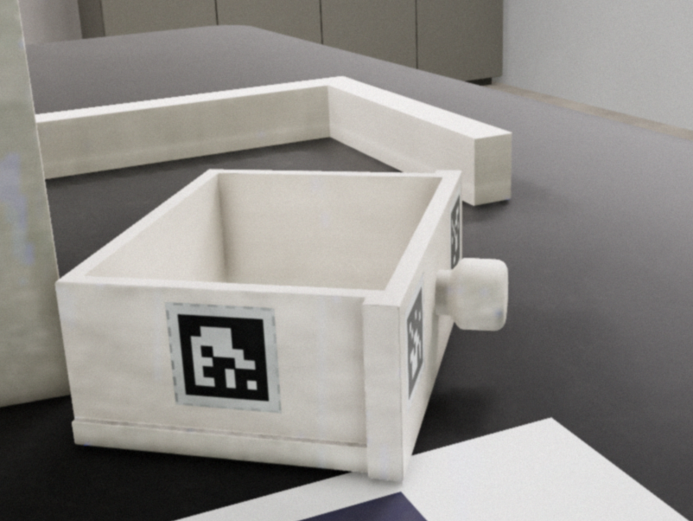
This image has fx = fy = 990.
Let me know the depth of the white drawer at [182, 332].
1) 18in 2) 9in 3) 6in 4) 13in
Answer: 2) 9in
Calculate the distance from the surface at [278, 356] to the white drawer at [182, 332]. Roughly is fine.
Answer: 1in
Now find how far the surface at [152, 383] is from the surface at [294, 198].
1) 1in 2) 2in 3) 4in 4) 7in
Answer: 3) 4in
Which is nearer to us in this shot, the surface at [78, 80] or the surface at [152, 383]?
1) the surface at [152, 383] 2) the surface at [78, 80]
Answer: 1) the surface at [152, 383]
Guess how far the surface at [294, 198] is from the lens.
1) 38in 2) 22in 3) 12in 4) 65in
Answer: 3) 12in
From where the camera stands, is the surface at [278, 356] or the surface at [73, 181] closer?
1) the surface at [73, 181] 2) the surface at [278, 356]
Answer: 2) the surface at [278, 356]
